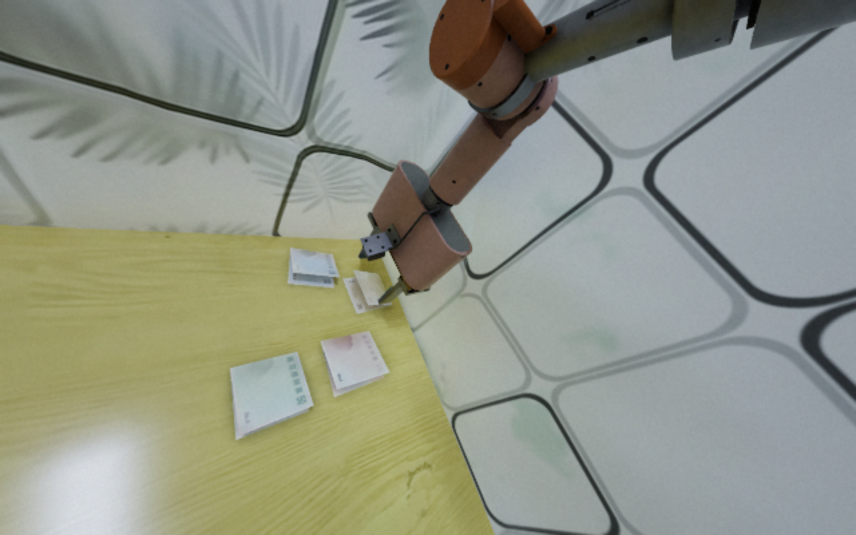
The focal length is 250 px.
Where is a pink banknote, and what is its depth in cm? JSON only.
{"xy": [347, 359], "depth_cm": 33.6}
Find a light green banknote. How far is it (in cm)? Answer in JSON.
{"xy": [268, 396], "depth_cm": 26.8}
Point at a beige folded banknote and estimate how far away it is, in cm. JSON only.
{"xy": [364, 289], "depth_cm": 40.4}
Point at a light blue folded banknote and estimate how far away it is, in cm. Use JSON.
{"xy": [324, 265], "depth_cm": 39.8}
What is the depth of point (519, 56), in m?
0.159
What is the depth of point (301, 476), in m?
0.258
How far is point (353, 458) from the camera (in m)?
0.292
